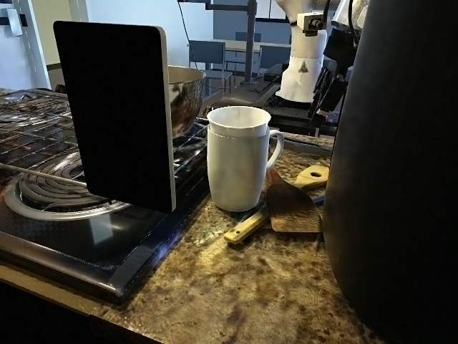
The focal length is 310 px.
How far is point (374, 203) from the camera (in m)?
0.265
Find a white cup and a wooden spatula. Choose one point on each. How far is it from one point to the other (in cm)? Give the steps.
White cup: at (246, 118), depth: about 48.0 cm
Wooden spatula: at (305, 216), depth: about 44.1 cm
Gap across the image: about 16.7 cm
Depth gap = 48.0 - 44.1 = 3.9 cm
Distance = sqrt(gap across the image^2 + depth gap^2) = sqrt(16.7^2 + 3.9^2) = 17.1 cm
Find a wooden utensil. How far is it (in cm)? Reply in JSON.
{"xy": [235, 236], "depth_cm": 40.3}
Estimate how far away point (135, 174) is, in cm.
20.4
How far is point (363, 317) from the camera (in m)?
0.306
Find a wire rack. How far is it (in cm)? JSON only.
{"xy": [59, 178], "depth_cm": 45.4}
